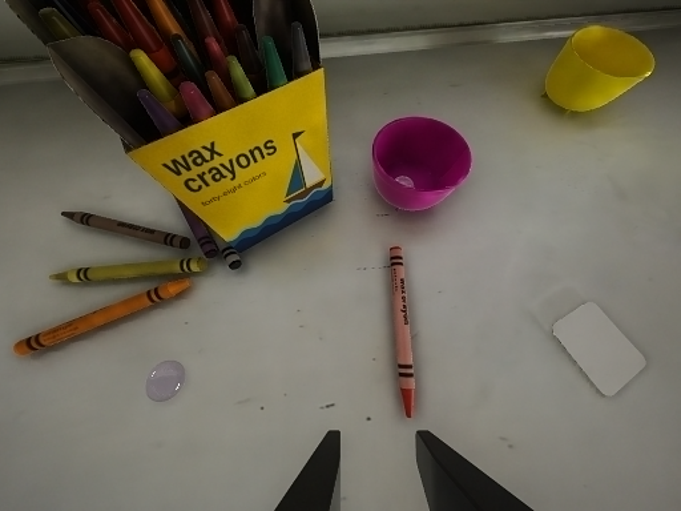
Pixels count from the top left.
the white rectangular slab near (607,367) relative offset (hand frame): Right: 13.4 cm, up: 0.5 cm, forward: 4.9 cm
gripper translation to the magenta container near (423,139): Right: 4.5 cm, up: 14.8 cm, forward: 7.3 cm
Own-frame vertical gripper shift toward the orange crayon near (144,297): Up
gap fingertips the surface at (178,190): 11.8 cm
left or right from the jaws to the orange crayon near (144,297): Left
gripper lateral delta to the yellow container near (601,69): Right: 20.8 cm
